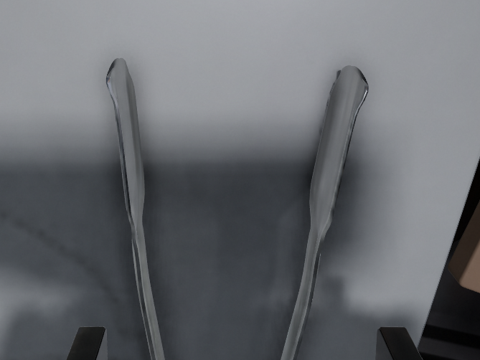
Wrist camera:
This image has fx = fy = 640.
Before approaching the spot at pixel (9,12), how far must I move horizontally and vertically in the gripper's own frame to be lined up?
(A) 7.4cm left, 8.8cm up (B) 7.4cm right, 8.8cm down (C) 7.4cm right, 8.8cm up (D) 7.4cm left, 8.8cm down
A
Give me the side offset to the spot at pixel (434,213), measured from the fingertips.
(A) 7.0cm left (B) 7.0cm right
B
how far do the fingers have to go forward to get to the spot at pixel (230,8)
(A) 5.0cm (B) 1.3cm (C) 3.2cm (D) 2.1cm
A
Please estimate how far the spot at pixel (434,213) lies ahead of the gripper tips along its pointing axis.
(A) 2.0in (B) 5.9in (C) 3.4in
A
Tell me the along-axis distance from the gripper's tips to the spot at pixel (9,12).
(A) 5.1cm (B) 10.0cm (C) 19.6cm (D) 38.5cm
A
